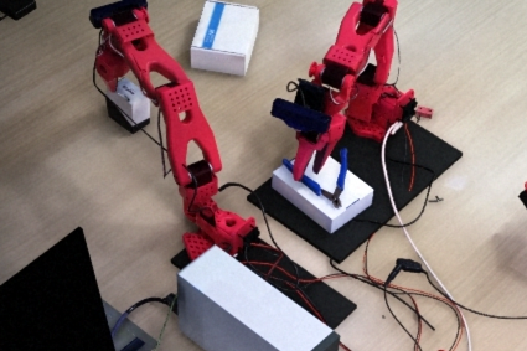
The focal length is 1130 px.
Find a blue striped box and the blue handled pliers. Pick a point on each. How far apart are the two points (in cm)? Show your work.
Blue striped box: pixel (211, 44), depth ~ 191.4 cm
Blue handled pliers: pixel (326, 194), depth ~ 173.1 cm
Gap in the image plane ~ 34.0 cm
Depth gap = 191.4 - 173.1 = 18.3 cm
Total distance = sqrt(gap in the image plane**2 + depth gap**2) = sqrt(34.0**2 + 18.3**2) = 38.6 cm
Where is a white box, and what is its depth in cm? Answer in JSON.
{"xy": [285, 186], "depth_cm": 175.1}
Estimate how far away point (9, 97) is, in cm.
184.6
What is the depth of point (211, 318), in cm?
151.0
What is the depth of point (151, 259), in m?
1.677
